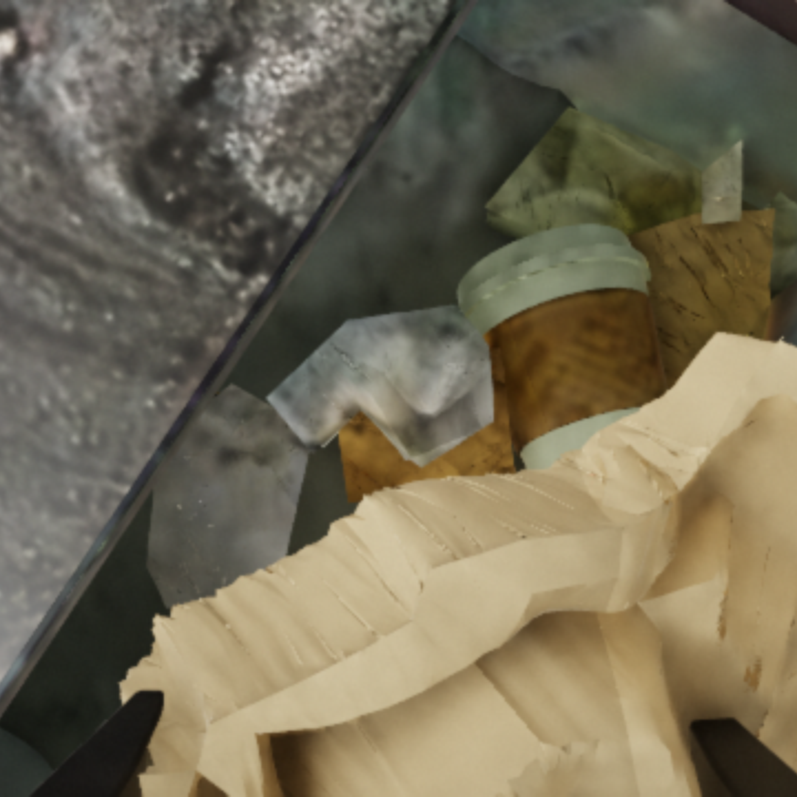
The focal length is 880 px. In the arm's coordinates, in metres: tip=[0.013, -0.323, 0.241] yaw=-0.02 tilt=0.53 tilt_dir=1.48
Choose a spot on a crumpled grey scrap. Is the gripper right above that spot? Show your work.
Crumpled grey scrap: at (373, 366)
Spot straight below the gripper: (372, 568)
Gap right in the image ≈ -0.001 m
Gap up in the image ≈ 0.078 m
Image right, in the arm's axes = (cos(yaw), sin(yaw)) = (cos(-0.02), sin(-0.02)) = (1.000, -0.020)
Image up, in the arm's axes = (-sin(yaw), cos(yaw)) = (0.020, 1.000)
Move = gap right × image right + gap up × image up = -0.001 × (1.000, -0.020) + 0.078 × (0.020, 1.000) = (0.001, 0.078) m
Goal = tip + move = (0.013, -0.323) + (0.001, 0.078) = (0.014, -0.245) m
Distance to move = √(0.001² + 0.078²) = 0.078 m
Lined up (within 0.02 m)? 0.078 ≥ 0.02, so no
